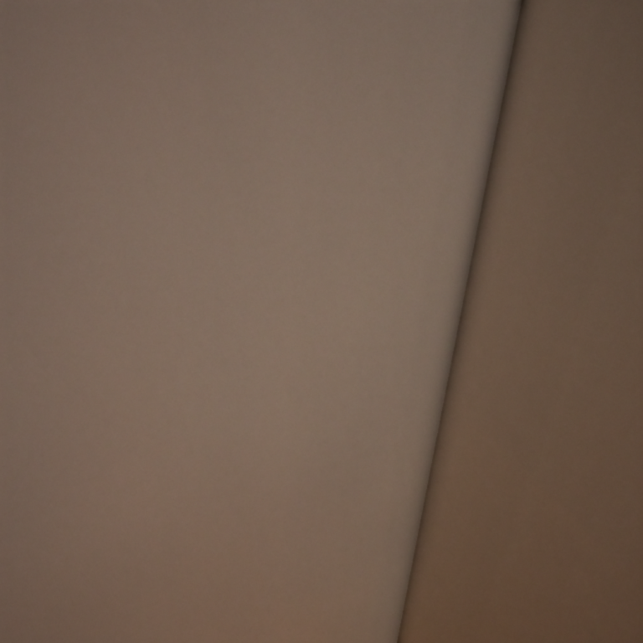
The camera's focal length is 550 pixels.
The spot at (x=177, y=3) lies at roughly 0.26 m from the camera.
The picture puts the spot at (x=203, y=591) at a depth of 0.47 m.
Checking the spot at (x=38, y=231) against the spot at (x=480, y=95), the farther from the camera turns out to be the spot at (x=480, y=95).
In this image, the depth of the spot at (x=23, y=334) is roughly 0.30 m.
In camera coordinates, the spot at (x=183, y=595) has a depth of 0.46 m.
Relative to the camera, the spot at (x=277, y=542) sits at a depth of 0.48 m.
